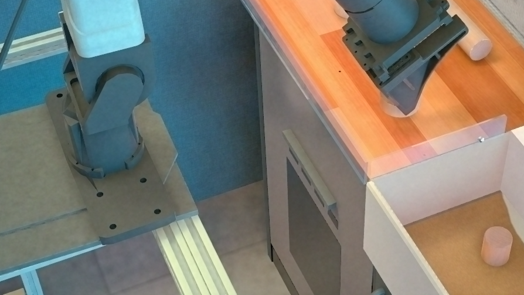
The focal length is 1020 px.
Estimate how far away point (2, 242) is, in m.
0.874
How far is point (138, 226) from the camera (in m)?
0.876
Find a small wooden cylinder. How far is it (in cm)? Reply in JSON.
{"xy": [501, 245], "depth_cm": 103.2}
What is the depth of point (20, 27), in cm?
128.5
